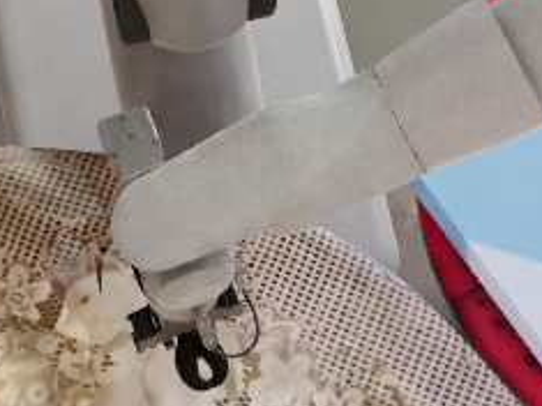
how much further back is the spot at (44,137) compared to the spot at (492,12)
Reply in plain English.
From the viewpoint, the spot at (44,137) is farther than the spot at (492,12) by approximately 1.03 metres.
Is the spot at (197,58) or is the spot at (363,51) the farther one from the camera? Reply in plain English.
In this photo, of the spot at (197,58) and the spot at (363,51), the more distant one is the spot at (363,51).
Compute the depth of the spot at (386,220) in camera coordinates. Reply in plain English.
Along the camera's viewing axis, the spot at (386,220) is 1.94 metres out.
Compute the depth of the spot at (330,24) in camera coordinates. Reply in plain English.
The photo places the spot at (330,24) at a depth of 2.02 metres.
Depth reading at the spot at (434,14)? Reply in plain English.
Looking through the camera, the spot at (434,14) is about 2.34 metres away.
Now find how far the spot at (492,12) is from the spot at (330,24). Reply in plain English.
Taking depth into account, the spot at (330,24) and the spot at (492,12) are 1.10 metres apart.
Work out how far the spot at (363,51) is from the spot at (197,58). Reply in plain English.
The spot at (197,58) lies at a distance from the spot at (363,51) of about 0.64 metres.
